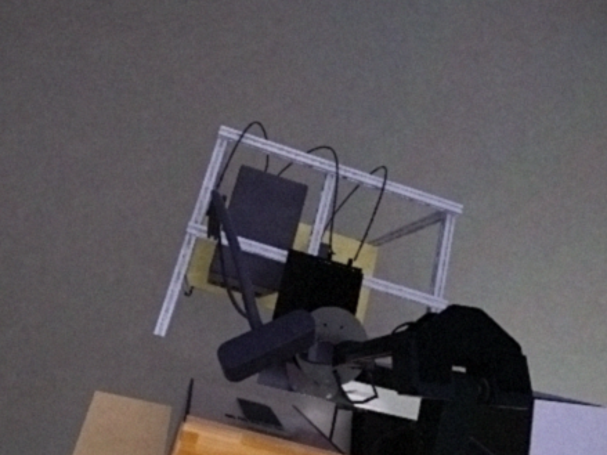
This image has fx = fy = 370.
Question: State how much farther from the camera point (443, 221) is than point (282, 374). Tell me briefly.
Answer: Close to 215 mm.

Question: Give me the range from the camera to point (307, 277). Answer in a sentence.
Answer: It's roughly 676 mm from the lens.

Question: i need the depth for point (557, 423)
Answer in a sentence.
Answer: The camera is 846 mm from point (557, 423).

